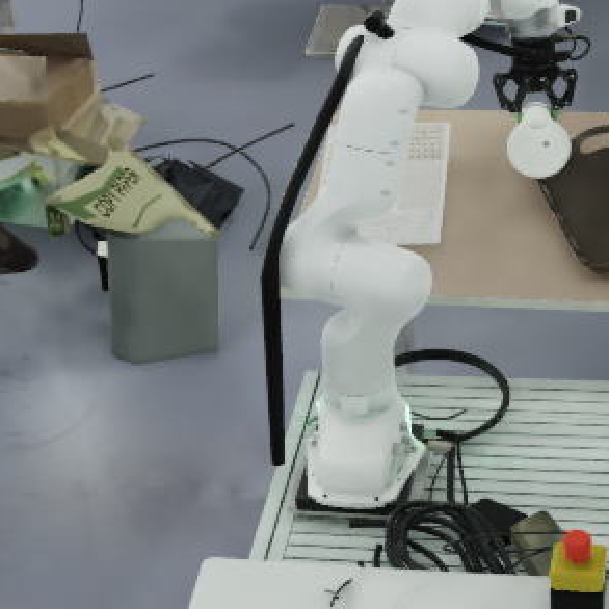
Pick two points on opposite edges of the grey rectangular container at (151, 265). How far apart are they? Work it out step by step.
Actual size: about 47.2 cm
Edges: (100, 168), (198, 355)
Apparent size = sqrt((198 - 100)^2 + (355 - 168)^2) = 211 px
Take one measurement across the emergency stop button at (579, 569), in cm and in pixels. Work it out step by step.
Actual size: about 7.7 cm
Edges: (550, 569), (606, 569)
Apparent size = 606 - 550 = 56 px
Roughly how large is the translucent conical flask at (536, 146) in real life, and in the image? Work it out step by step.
Actual size: about 10.2 cm
Edges: (515, 168), (558, 125)
Apparent size = sqrt((558 - 515)^2 + (168 - 125)^2) = 61 px
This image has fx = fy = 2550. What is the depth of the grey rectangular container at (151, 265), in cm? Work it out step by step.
Distance = focal length * actual size / apparent size = 2550 * 47.2 / 211 = 570.4 cm
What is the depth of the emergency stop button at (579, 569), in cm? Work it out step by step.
Distance = focal length * actual size / apparent size = 2550 * 7.7 / 56 = 350.6 cm
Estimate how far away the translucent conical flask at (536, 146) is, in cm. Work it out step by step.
Distance = focal length * actual size / apparent size = 2550 * 10.2 / 61 = 426.4 cm
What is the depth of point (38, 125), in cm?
605.1
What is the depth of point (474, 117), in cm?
463.0
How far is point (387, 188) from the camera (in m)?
3.809
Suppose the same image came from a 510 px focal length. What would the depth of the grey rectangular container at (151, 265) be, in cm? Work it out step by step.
Distance = focal length * actual size / apparent size = 510 * 47.2 / 211 = 114.1 cm
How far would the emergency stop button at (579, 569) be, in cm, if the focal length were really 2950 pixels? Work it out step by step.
Distance = focal length * actual size / apparent size = 2950 * 7.7 / 56 = 405.6 cm
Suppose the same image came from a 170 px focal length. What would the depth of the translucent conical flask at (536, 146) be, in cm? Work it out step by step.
Distance = focal length * actual size / apparent size = 170 * 10.2 / 61 = 28.4 cm
